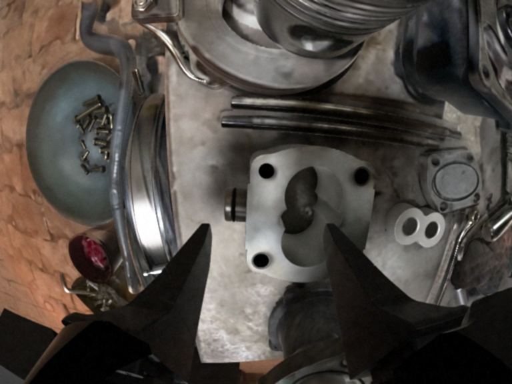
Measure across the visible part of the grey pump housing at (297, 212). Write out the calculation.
Actual size ≈ 11.2 cm
Endpoints: (224, 202), (369, 222)
Size in pixels = √((369 − 224)² + (222 − 202)²) = 146 px
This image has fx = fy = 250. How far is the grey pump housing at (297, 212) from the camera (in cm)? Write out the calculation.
Depth = focal length × actual size / size in pixels = 250 × 11.2 / 146 = 19.2 cm
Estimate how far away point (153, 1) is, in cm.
15.1
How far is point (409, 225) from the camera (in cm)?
24.4
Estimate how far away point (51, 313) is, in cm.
80.4
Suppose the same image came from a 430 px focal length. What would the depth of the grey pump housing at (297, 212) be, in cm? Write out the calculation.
Depth = focal length × actual size / size in pixels = 430 × 11.2 / 146 = 33.0 cm
